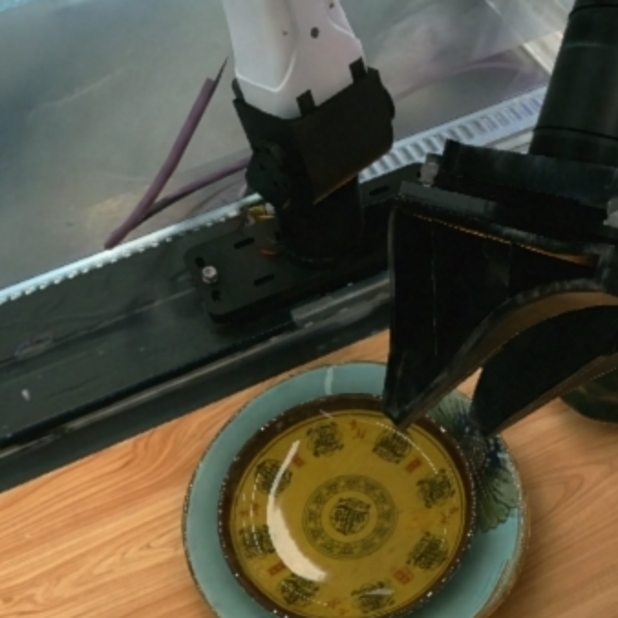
What's the distance to the surface at <114, 70> from the camera position, in inches? Leave out the unit.
32.7

Find the depth of the surface at <437, 503>. Report lengths in inches. Leave out the unit.
19.4

camera to the surface at <66, 152> longer than camera to the yellow brown patterned dish at <401, 531>? Reply YES or NO.
YES

Which of the surface at <436, 99> and the surface at <194, 384> is at the greater distance from the camera?
surface at <436, 99>

Going by depth from the camera, is the surface at <518, 337> the nearer one relative to the surface at <275, 602>? Reply YES or NO.
YES

Estimate the true distance between the surface at <275, 602> and the surface at <437, 503>. Report lengths in inches. Leave out the unit.
4.3

